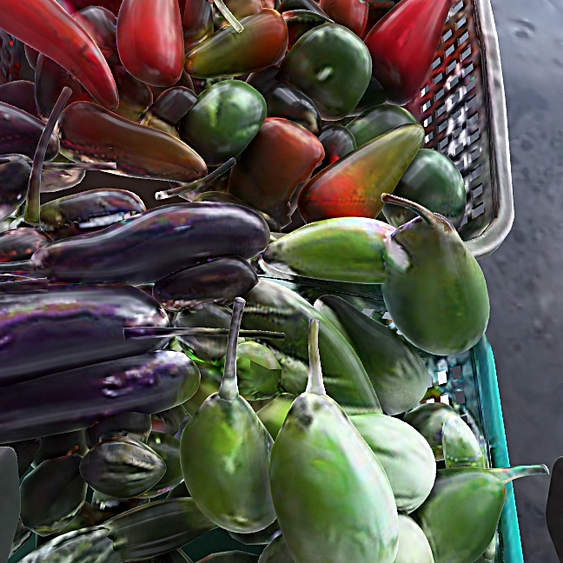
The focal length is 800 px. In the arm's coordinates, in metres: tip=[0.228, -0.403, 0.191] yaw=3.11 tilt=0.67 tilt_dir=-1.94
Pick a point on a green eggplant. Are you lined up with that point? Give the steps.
Green eggplant: pixel (341, 467)
Spot straight below the gripper: (90, 543)
Error right in the image ≈ 0.102 m
Error up in the image ≈ 0.033 m
Image right, in the arm's axes = (cos(yaw), sin(yaw)) = (cos(3.11), sin(3.11)) = (-1.000, 0.032)
Image up, in the arm's axes = (-sin(yaw), cos(yaw)) = (-0.032, -1.000)
Move = error right × image right + error up × image up = 0.102 × (-1.000, 0.032) + 0.033 × (-0.032, -1.000) = (-0.103, -0.030) m
New position = tip + move = (0.228, -0.403) + (-0.103, -0.030) = (0.125, -0.433) m
Length of the move = √((-0.103)² + (-0.030)²) = 0.107 m
Lined up (within 0.02 m)? 0.107 ≥ 0.02, so no
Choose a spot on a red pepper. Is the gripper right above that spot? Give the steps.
Red pepper: pixel (137, 24)
Spot straight below the gripper: (90, 543)
Error right in the image ≈ 0.009 m
Error up in the image ≈ 0.289 m
Image right, in the arm's axes = (cos(yaw), sin(yaw)) = (cos(3.11), sin(3.11)) = (-1.000, 0.032)
Image up, in the arm's axes = (-sin(yaw), cos(yaw)) = (-0.032, -1.000)
Move = error right × image right + error up × image up = 0.009 × (-1.000, 0.032) + 0.289 × (-0.032, -1.000) = (-0.018, -0.289) m
New position = tip + move = (0.228, -0.403) + (-0.018, -0.289) = (0.210, -0.692) m
Length of the move = √((-0.018)² + (-0.289)²) = 0.290 m
Lined up (within 0.02 m)? 0.290 ≥ 0.02, so no
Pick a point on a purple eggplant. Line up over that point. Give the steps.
Purple eggplant: pixel (94, 254)
Spot straight below the gripper: (90, 543)
Error right in the image ≈ -0.008 m
Error up in the image ≈ 0.135 m
Image right, in the arm's axes = (cos(yaw), sin(yaw)) = (cos(3.11), sin(3.11)) = (-1.000, 0.032)
Image up, in the arm's axes = (-sin(yaw), cos(yaw)) = (-0.032, -1.000)
Move = error right × image right + error up × image up = -0.008 × (-1.000, 0.032) + 0.135 × (-0.032, -1.000) = (0.004, -0.135) m
New position = tip + move = (0.228, -0.403) + (0.004, -0.135) = (0.232, -0.538) m
Length of the move = √(0.004² + (-0.135)²) = 0.135 m
Lined up to begin with (within 0.02 m)? 0.135 ≥ 0.02, so no
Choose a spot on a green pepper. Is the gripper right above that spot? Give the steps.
Green pepper: pixel (215, 119)
Spot straight below the gripper: (90, 543)
Error right in the image ≈ 0.060 m
Error up in the image ≈ 0.246 m
Image right, in the arm's axes = (cos(yaw), sin(yaw)) = (cos(3.11), sin(3.11)) = (-1.000, 0.032)
Image up, in the arm's axes = (-sin(yaw), cos(yaw)) = (-0.032, -1.000)
Move = error right × image right + error up × image up = 0.060 × (-1.000, 0.032) + 0.246 × (-0.032, -1.000) = (-0.068, -0.244) m
New position = tip + move = (0.228, -0.403) + (-0.068, -0.244) = (0.160, -0.647) m
Length of the move = √((-0.068)² + (-0.244)²) = 0.253 m
Lined up (within 0.02 m)? 0.253 ≥ 0.02, so no
